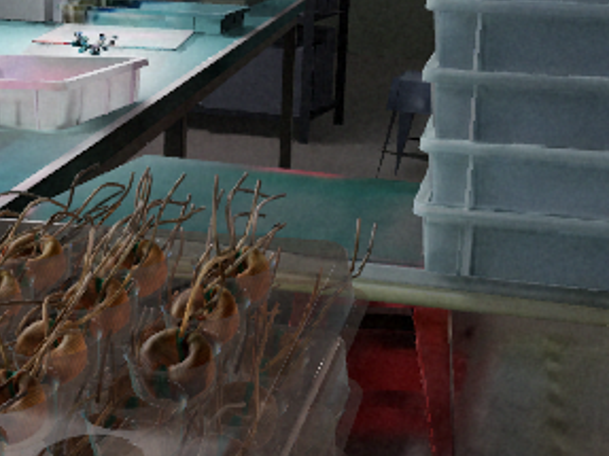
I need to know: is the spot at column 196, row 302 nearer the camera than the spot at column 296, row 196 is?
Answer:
Yes
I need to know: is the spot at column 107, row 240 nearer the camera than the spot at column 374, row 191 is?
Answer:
Yes
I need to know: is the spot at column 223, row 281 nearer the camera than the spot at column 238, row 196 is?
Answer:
Yes
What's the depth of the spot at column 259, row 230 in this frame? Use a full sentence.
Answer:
The distance between the lens and the spot at column 259, row 230 is 1.35 meters.
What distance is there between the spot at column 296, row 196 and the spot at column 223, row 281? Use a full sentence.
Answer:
The distance from the spot at column 296, row 196 to the spot at column 223, row 281 is 1.12 meters.
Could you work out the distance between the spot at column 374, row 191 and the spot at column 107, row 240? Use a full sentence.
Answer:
Going straight from the spot at column 374, row 191 to the spot at column 107, row 240 covers 1.14 meters.
